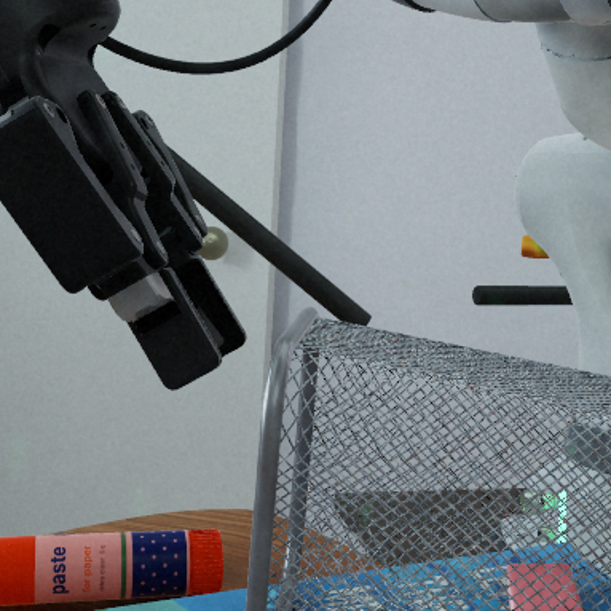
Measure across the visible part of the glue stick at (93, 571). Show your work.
Real size: about 2.7 cm
Endpoints: (92, 532), (95, 599)
Size in the image = sqrt((95 - 92)^2 + (599 - 532)^2) = 67 px
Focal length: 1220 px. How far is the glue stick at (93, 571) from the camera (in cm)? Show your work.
Distance from the camera = focal length * real size / size in the image = 1220 * 2.7 / 67 = 49.2 cm
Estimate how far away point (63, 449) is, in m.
1.910
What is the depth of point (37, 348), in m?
1.907
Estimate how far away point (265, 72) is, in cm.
177.4
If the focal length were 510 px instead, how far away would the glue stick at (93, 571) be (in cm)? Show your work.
Distance from the camera = focal length * real size / size in the image = 510 * 2.7 / 67 = 20.6 cm
